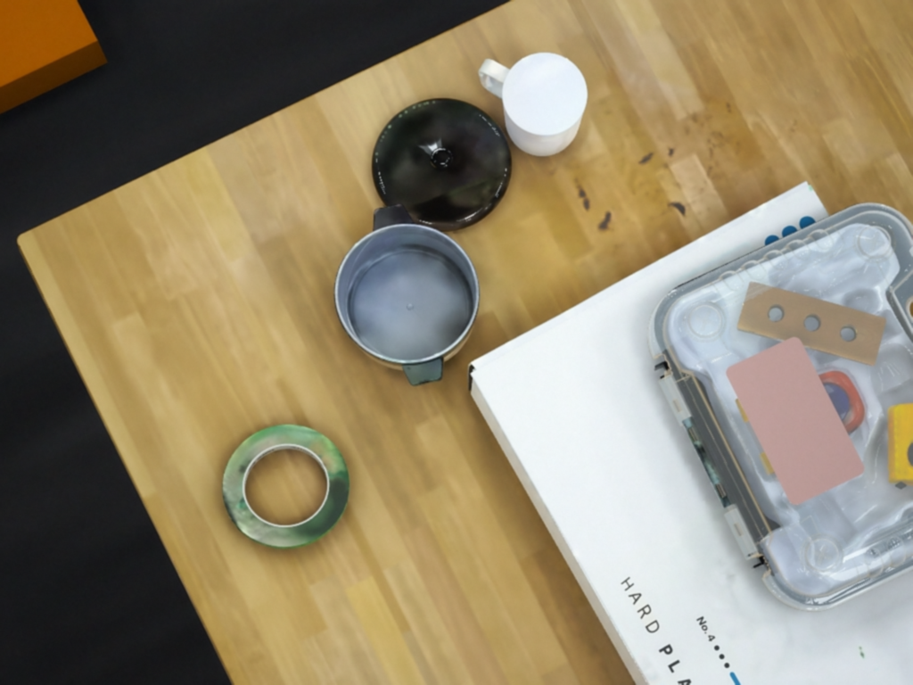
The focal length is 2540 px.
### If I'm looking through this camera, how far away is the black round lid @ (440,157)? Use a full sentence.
The range from the camera to the black round lid @ (440,157) is 2.23 metres.

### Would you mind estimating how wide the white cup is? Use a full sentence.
From the image, the width of the white cup is estimated at 0.08 metres.

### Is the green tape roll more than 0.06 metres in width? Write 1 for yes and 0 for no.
1

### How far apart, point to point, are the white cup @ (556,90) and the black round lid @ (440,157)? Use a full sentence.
The actual distance between the white cup @ (556,90) and the black round lid @ (440,157) is close to 0.12 metres.

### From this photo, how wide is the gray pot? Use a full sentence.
The physical width of the gray pot comes out to 0.13 metres.

